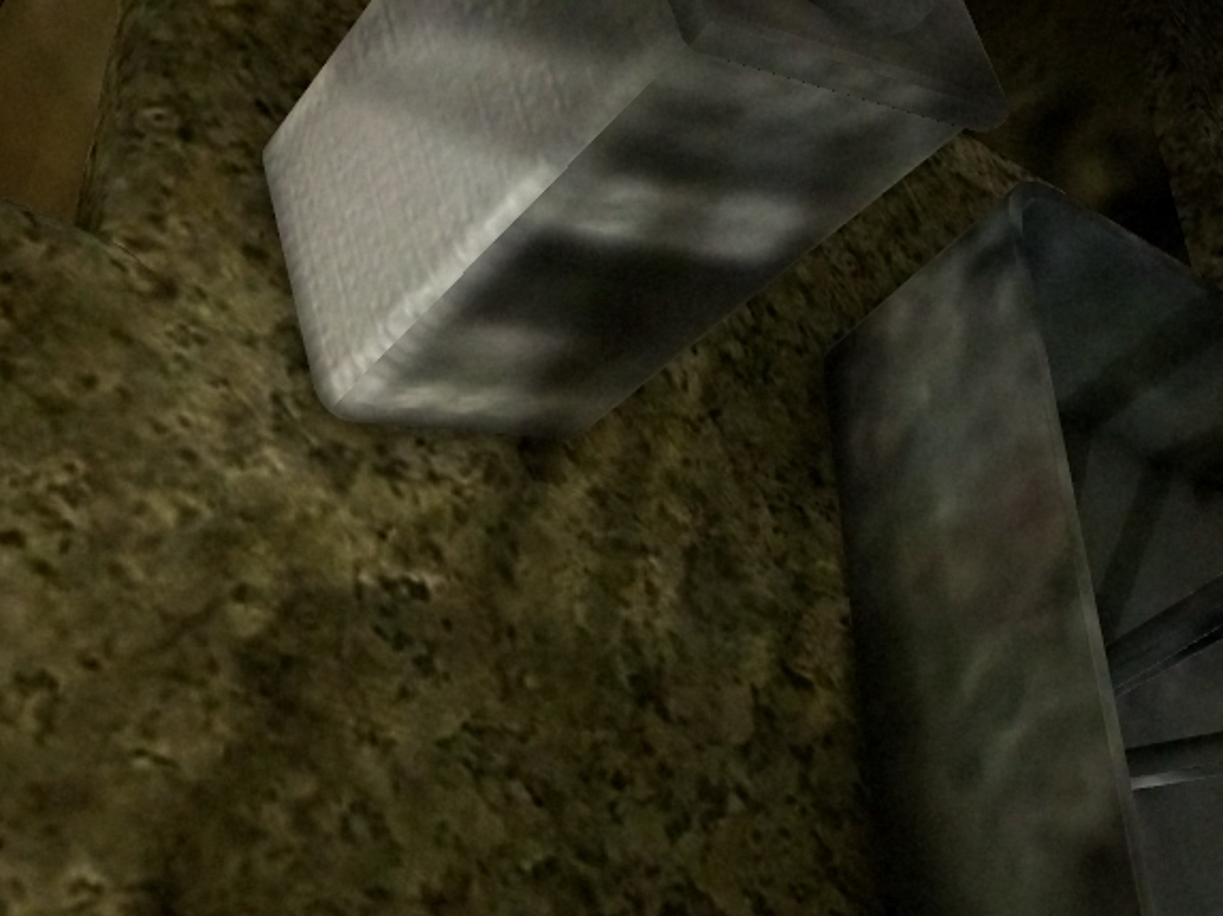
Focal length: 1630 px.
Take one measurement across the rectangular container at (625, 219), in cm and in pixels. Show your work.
Physical size ≈ 12.7 cm
Endpoints: (275, 219), (851, 219)
Size in pixels = 851 - 275 = 576 px
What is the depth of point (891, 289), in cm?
51.1
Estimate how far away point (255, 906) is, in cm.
29.3
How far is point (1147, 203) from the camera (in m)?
0.735
